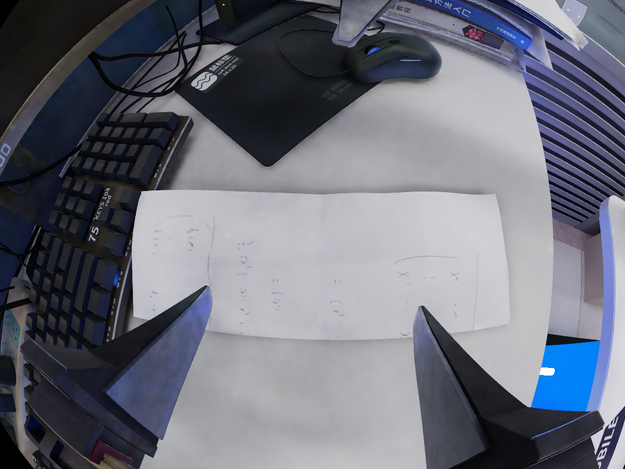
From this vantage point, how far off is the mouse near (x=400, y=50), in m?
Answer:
Roughly 0.22 m from the viewpoint.
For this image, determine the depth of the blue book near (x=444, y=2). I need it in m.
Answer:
Approximately 0.22 m.
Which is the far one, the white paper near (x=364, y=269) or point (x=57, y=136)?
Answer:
Probably point (x=57, y=136).
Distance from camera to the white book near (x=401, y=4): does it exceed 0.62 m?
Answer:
no
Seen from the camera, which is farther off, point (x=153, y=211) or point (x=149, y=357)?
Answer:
Point (x=153, y=211) is farther.
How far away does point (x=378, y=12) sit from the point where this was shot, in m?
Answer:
0.11 m or so.
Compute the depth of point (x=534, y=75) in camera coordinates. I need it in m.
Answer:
Close to 0.44 m.
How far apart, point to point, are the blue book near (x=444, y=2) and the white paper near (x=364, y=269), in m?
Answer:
0.36 m
